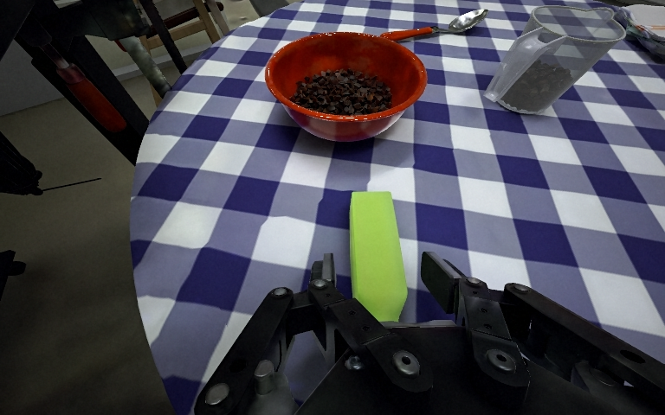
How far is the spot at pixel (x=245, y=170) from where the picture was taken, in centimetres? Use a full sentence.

The spot at pixel (x=245, y=170) has a depth from the camera of 24.5 cm.

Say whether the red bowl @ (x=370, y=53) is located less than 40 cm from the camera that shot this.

yes

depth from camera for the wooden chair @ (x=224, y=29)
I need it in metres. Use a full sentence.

Along the camera's viewing axis, the wooden chair @ (x=224, y=29) is 1.319 m out.

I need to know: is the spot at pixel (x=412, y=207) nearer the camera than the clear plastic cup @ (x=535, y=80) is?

yes

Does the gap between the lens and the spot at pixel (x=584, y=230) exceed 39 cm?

no

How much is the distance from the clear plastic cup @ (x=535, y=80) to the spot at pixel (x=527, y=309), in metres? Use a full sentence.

Measured in 3D, the distance from the clear plastic cup @ (x=535, y=80) to the spot at pixel (x=527, y=309) is 0.278 m.

